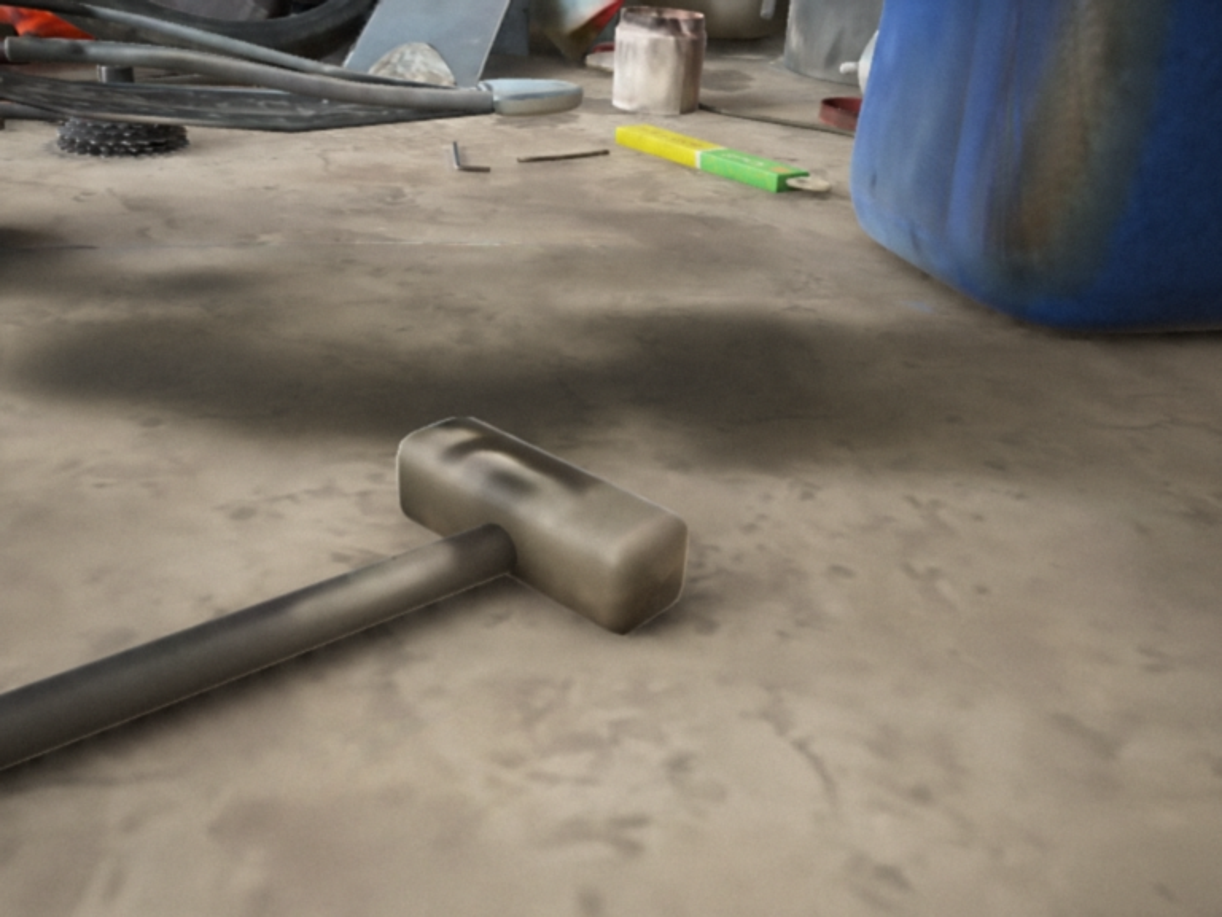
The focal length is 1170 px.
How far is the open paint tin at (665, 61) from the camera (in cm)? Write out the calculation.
Actual span ≈ 9.7 cm
Opposite edges: (614, 58), (703, 64)
Apparent span = √((703 - 614)² + (64 - 58)²) = 89 px
Distance from the camera = focal length · actual span / apparent span = 1170 · 9.7 / 89 = 127.5 cm
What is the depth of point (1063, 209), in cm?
67.7
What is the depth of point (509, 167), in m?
1.01
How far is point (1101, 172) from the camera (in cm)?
66.3
